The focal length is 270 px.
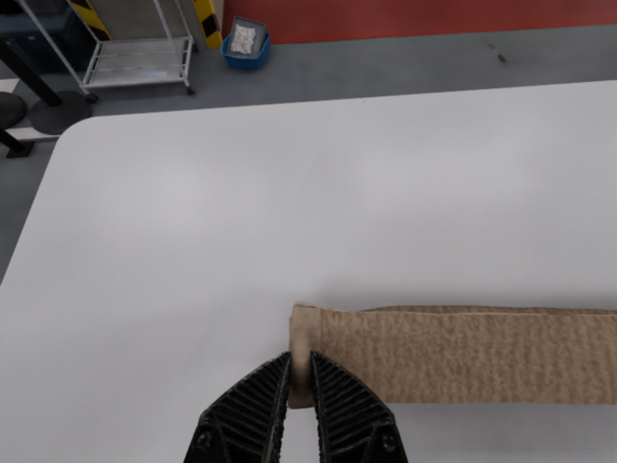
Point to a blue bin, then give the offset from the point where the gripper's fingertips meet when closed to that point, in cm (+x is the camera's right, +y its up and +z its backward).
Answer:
[246,61], offset (-35.1, 103.6, -138.0)

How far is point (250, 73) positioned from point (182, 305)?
1.70 meters

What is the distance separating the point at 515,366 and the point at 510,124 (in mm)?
280

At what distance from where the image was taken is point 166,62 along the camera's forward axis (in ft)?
4.88

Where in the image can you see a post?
(50,118)

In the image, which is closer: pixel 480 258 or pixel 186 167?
pixel 480 258

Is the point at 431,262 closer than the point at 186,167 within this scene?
Yes

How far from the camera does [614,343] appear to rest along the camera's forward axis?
0.16m

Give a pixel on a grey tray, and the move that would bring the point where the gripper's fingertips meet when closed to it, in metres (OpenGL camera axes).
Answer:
(259, 38), offset (-0.281, 1.199, -1.422)

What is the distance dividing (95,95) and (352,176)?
180.5 centimetres

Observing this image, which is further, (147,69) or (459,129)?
(147,69)

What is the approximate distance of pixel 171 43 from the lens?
1.27m

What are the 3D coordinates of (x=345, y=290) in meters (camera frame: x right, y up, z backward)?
(0.032, -0.050, -0.228)

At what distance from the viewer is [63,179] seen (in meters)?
0.28

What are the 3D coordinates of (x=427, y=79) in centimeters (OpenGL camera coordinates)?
(69.4, 88.5, -155.2)

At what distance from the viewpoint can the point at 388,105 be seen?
12.73 inches

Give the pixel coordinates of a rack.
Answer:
[165,64]

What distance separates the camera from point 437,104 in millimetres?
325

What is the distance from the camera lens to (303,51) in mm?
1668

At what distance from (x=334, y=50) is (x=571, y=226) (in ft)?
5.95

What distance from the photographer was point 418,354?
0.513 ft
